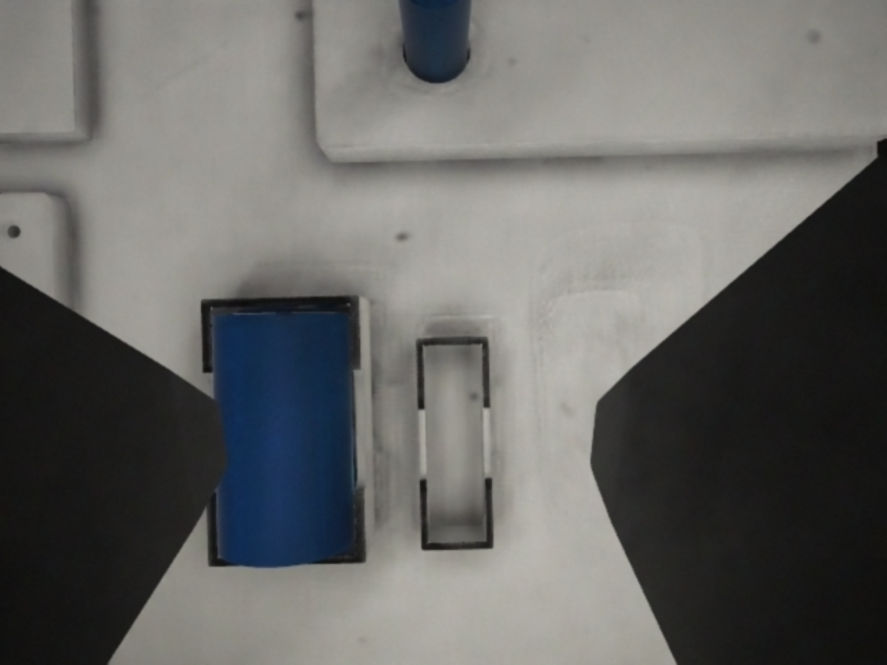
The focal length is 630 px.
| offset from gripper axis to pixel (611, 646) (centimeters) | right 5.2, then down 9.7 |
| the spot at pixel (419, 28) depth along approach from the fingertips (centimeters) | 6.5 |
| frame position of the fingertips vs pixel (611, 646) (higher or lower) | higher |
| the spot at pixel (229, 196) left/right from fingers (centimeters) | left 5.4 |
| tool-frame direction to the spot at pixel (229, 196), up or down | up |
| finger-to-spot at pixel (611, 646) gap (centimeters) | 11.9 |
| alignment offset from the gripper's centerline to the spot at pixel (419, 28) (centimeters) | right 0.0, then up 6.0 |
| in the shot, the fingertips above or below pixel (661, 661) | above |
